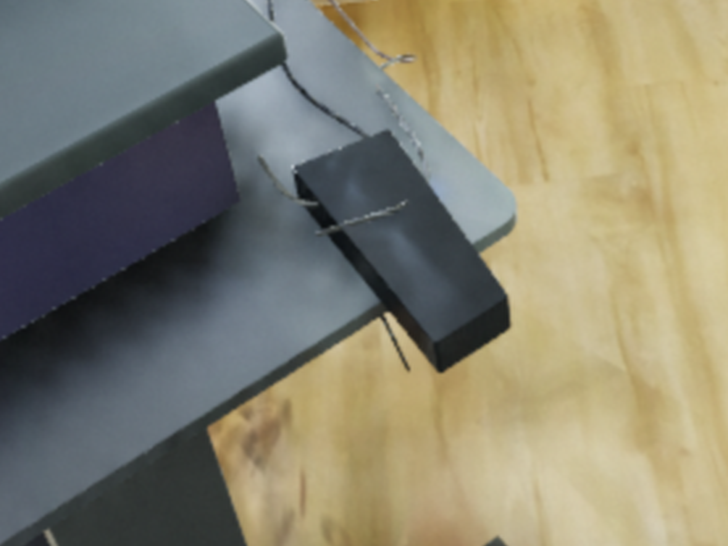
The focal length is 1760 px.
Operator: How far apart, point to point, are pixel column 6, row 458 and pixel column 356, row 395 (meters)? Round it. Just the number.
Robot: 0.9
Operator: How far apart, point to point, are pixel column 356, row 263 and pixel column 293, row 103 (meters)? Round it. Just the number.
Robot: 0.2
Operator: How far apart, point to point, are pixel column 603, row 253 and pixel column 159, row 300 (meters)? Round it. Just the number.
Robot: 1.0
